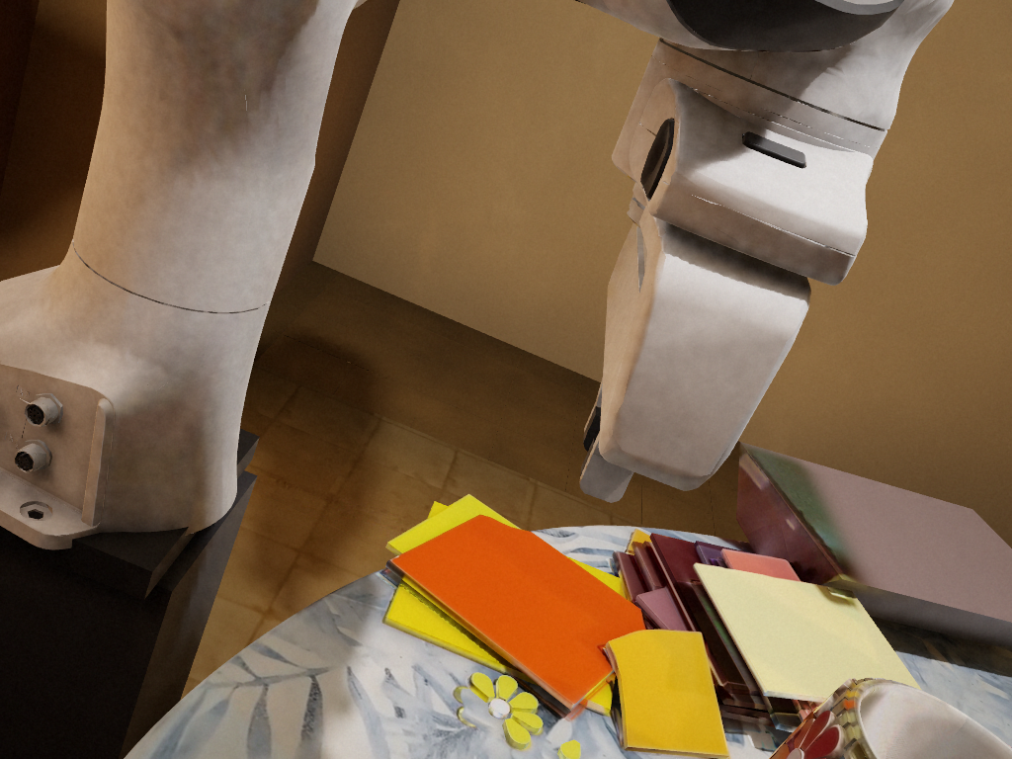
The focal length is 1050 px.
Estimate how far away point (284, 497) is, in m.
1.915
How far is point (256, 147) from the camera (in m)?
0.504
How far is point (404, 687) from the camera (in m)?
0.588
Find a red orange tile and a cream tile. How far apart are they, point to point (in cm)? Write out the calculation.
Red orange tile: at (564, 614), depth ≈ 68.3 cm
Cream tile: at (784, 622), depth ≈ 71.3 cm
Difference across the image ≈ 15.1 cm
Depth difference = 71.3 - 68.3 = 3.0 cm
Distance = √(difference across the image² + depth difference²) = √(15.1² + 3.0²) = 15.4 cm
